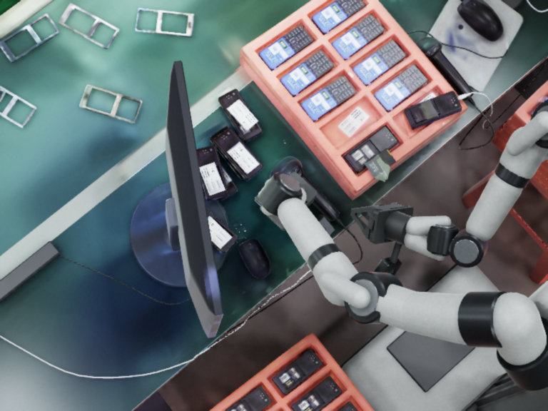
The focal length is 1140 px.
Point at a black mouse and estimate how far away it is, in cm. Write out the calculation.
Position in the image: (262, 269)
Edge pixels: (246, 240), (264, 277)
Size in pixels = sqrt((264 - 246)^2 + (277 - 240)^2) = 41 px
Real size: about 8.4 cm
Depth = focal length * real size / size in pixels = 1140 * 8.4 / 41 = 233.6 cm
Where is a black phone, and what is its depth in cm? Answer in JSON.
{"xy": [385, 141], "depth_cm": 234.7}
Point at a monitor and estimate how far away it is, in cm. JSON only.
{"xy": [181, 238], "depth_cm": 215.0}
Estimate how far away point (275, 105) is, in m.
2.421
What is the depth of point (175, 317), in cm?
230.9
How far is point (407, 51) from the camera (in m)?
2.410
